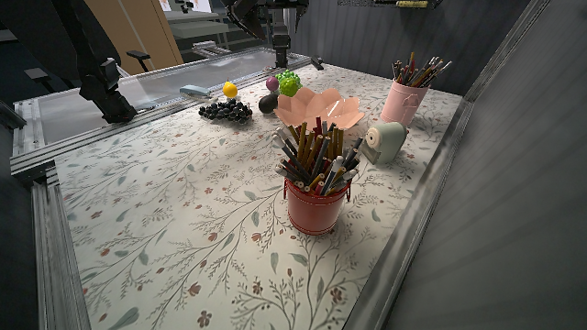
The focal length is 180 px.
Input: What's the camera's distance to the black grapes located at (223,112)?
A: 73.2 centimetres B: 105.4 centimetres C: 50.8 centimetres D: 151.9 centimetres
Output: C: 50.8 centimetres
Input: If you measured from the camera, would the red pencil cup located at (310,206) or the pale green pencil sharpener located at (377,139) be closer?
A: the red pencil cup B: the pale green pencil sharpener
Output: A: the red pencil cup
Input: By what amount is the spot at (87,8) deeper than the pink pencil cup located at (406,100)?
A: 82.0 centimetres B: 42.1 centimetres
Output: A: 82.0 centimetres
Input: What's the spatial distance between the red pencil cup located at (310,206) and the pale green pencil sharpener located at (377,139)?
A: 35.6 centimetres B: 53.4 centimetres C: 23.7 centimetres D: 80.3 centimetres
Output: C: 23.7 centimetres
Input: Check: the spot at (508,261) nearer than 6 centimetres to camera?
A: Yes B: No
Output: B: No
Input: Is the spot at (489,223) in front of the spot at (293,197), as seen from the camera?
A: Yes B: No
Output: A: Yes
